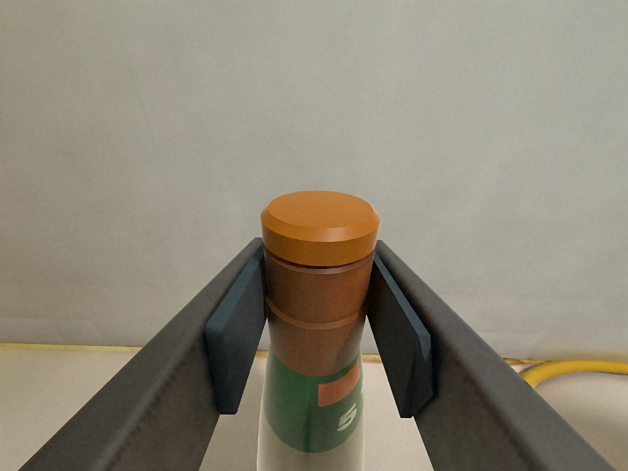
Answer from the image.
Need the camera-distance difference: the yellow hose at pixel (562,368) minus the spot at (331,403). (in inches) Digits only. 8.6
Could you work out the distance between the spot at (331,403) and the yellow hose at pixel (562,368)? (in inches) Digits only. 16.1
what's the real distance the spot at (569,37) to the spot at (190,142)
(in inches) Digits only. 11.0
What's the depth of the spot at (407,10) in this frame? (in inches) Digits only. 5.5
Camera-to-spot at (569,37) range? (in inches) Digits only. 5.7
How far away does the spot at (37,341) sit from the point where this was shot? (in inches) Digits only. 12.4
